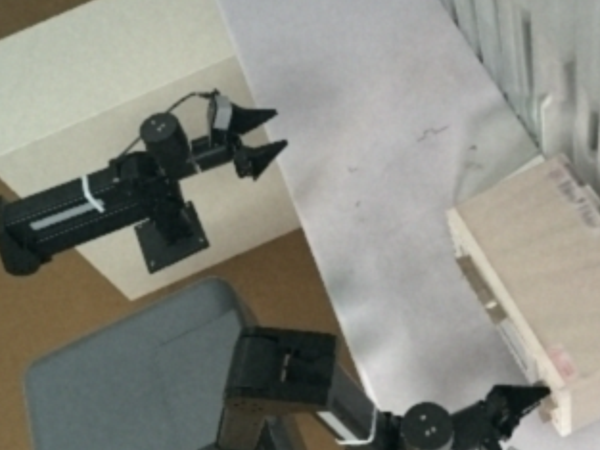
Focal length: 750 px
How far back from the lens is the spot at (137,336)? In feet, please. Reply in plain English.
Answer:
Looks like 5.0 feet.
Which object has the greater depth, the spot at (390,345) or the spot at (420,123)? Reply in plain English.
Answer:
The spot at (420,123) is the more distant one.
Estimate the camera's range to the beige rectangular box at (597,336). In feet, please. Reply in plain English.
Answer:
3.2 feet, roughly.
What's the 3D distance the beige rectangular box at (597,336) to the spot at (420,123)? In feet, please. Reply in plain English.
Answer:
Close to 2.3 feet.
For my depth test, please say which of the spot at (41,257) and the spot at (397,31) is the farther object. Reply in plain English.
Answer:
The spot at (397,31) sits farther back.
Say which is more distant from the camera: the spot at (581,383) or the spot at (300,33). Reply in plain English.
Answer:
The spot at (300,33) is the more distant one.
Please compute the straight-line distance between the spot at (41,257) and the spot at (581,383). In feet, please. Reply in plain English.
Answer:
Straight line: 3.1 feet.
